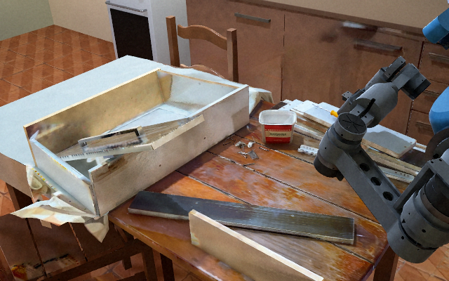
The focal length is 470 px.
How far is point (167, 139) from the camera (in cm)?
107.1
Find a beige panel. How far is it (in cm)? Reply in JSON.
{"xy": [220, 238], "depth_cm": 106.7}
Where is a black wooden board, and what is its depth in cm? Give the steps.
Position in the image: (270, 216)
Edges: (132, 200), (354, 231)
Size in the image = sqrt((354 - 132)^2 + (231 - 200)^2) = 224 px
Real size ≈ 59.0 cm
Depth = focal length * real size / size in the image = 470 * 59.0 / 224 = 123.8 cm
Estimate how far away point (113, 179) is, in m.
1.250
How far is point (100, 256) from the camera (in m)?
1.595
